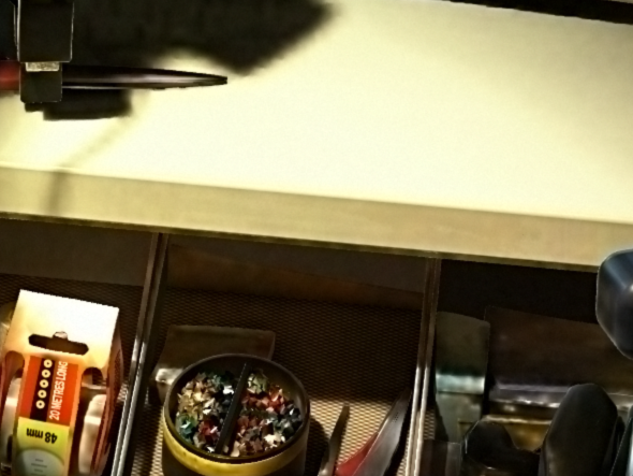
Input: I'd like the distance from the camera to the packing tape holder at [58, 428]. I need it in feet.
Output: 6.6 feet.
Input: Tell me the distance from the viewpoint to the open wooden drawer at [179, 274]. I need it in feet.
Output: 7.2 feet.
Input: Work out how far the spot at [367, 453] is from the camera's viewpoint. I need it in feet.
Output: 6.8 feet.
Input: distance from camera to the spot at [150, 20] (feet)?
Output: 6.7 feet.
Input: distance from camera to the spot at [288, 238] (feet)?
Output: 6.4 feet.
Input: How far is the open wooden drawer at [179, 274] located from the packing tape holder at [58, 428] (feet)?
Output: 0.7 feet.
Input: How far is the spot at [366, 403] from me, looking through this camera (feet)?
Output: 6.9 feet.
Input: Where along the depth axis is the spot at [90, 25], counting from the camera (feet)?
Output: 6.7 feet.
